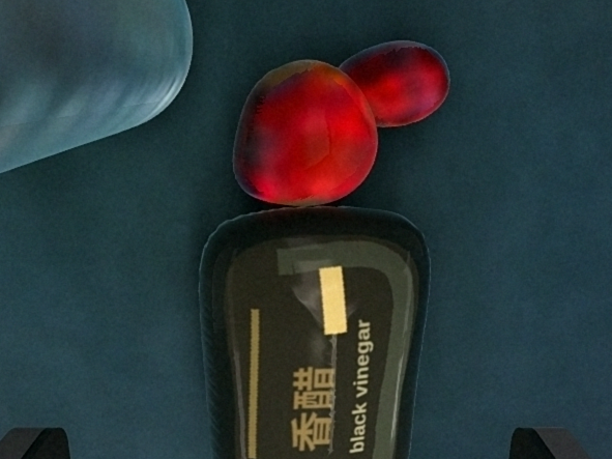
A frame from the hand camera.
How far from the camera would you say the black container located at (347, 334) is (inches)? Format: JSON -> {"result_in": 4.5}
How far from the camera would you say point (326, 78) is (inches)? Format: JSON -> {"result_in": 4.1}
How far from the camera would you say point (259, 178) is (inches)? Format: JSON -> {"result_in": 4.4}
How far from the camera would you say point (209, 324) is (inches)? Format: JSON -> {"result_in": 4.7}
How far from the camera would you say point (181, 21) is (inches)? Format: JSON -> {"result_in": 4.3}
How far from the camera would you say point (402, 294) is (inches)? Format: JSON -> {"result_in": 4.6}
